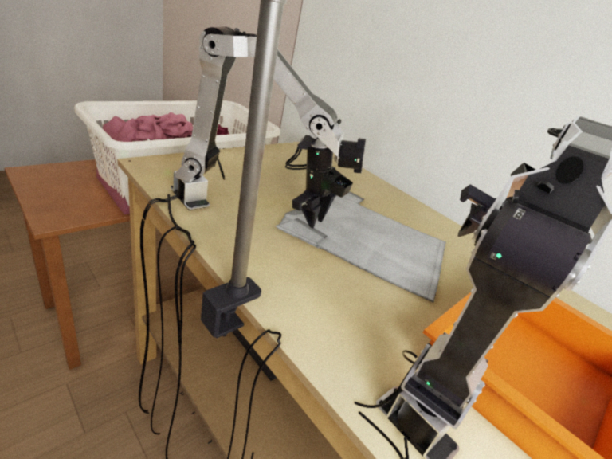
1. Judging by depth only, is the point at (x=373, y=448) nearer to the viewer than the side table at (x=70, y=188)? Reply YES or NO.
YES
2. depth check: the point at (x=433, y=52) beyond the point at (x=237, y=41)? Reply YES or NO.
YES
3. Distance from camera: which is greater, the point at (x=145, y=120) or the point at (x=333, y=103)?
the point at (x=333, y=103)
